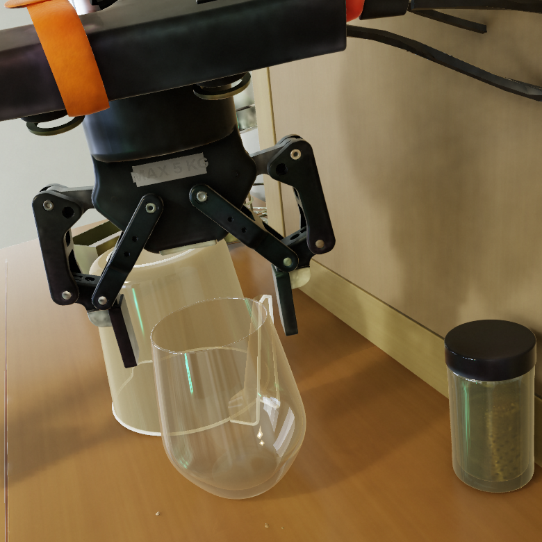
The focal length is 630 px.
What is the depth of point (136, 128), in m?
0.27
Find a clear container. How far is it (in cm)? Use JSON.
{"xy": [210, 418], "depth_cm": 33.5}
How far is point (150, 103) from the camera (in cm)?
26.7
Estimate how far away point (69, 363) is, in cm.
60.3
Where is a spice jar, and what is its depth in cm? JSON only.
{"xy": [499, 456], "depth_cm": 33.1}
